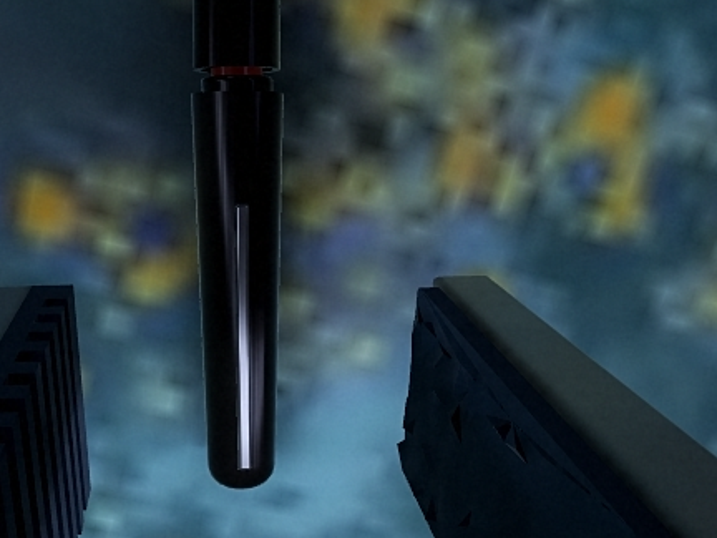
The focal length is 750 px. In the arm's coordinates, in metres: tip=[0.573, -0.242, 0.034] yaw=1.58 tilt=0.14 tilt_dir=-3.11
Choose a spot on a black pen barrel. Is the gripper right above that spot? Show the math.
Black pen barrel: at (241, 30)
Where the gripper would land: (231, 332)
Offset right in the image ≈ 0.002 m
Offset up in the image ≈ 0.039 m
Image right, in the arm's axes = (cos(yaw), sin(yaw)) = (cos(1.58), sin(1.58)) = (-0.009, 1.000)
Image up, in the arm's axes = (-sin(yaw), cos(yaw)) = (-1.000, -0.009)
Move = offset right × image right + offset up × image up = 0.002 × (-0.009, 1.000) + 0.039 × (-1.000, -0.009) = (-0.039, 0.002) m
Goal = tip + move = (0.573, -0.242) + (-0.039, 0.002) = (0.534, -0.240) m
Length of the move = √((-0.039)² + 0.002²) = 0.039 m
Lined up (within 0.02 m)? 0.039 ≥ 0.02, so no
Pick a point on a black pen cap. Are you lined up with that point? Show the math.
Black pen cap: at (229, 168)
Where the gripper would land: (231, 332)
Offset right in the image ≈ 0.000 m
Offset up in the image ≈ 0.022 m
Image right, in the arm's axes = (cos(yaw), sin(yaw)) = (cos(1.58), sin(1.58)) = (-0.009, 1.000)
Image up, in the arm's axes = (-sin(yaw), cos(yaw)) = (-1.000, -0.009)
Move = offset right × image right + offset up × image up = 0.000 × (-0.009, 1.000) + 0.022 × (-1.000, -0.009) = (-0.022, 0.000) m
Goal = tip + move = (0.573, -0.242) + (-0.022, 0.000) = (0.551, -0.242) m
Length of the move = √((-0.022)² + 0.000²) = 0.022 m
Lined up (within 0.02 m)? 0.022 ≥ 0.02, so no
